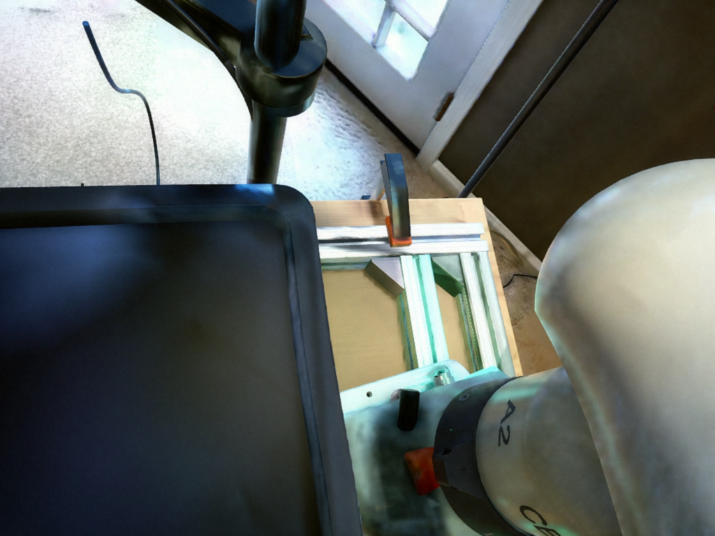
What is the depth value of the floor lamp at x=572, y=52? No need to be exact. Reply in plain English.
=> The distance from the camera to the floor lamp at x=572, y=52 is 0.79 meters.
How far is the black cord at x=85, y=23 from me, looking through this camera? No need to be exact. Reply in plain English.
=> The black cord at x=85, y=23 sits 0.27 meters from the camera.
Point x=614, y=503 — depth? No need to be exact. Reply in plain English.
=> Point x=614, y=503 has a depth from the camera of 0.16 meters.
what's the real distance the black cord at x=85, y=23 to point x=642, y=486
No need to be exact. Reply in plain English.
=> A straight line from the black cord at x=85, y=23 to point x=642, y=486 would be 0.33 meters long.
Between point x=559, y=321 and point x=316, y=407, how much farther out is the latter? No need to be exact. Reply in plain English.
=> Subtracting the depth of point x=559, y=321 from that of point x=316, y=407 gives 0.10 meters.
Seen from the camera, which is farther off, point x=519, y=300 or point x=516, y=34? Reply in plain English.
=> Of point x=519, y=300 and point x=516, y=34, the one with the larger depth is point x=519, y=300.
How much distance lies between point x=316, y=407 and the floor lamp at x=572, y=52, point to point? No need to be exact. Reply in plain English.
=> The distance of point x=316, y=407 from the floor lamp at x=572, y=52 is about 0.75 meters.
